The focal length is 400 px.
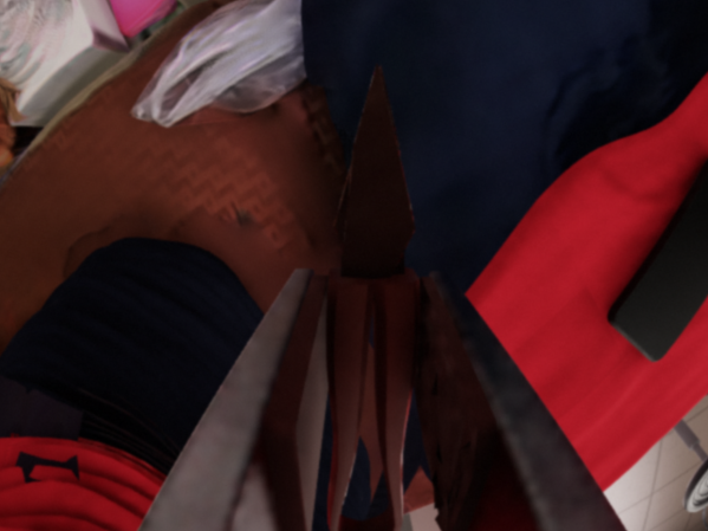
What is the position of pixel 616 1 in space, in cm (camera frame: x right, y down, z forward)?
(16.6, -17.3, 18.0)

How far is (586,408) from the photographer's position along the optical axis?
0.235 m

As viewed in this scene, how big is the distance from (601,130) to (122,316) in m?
0.348

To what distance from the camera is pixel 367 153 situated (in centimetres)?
6.2

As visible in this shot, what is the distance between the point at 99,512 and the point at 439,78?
27.4cm

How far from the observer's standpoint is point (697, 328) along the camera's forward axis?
22.5 centimetres

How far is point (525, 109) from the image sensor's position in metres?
0.211

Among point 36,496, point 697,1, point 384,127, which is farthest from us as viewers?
point 697,1

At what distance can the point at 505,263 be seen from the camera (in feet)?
0.704

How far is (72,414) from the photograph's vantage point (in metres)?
0.138

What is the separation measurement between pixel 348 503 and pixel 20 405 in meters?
0.276

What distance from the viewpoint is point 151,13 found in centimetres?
30.9

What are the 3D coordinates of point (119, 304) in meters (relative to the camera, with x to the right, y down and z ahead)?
(-0.161, 0.025, 0.242)

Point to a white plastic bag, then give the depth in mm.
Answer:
(220, 71), 234 mm

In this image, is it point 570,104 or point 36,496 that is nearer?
point 36,496

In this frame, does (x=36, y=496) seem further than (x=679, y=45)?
No

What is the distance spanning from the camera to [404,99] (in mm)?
230

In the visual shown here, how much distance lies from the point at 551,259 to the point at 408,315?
0.185 m
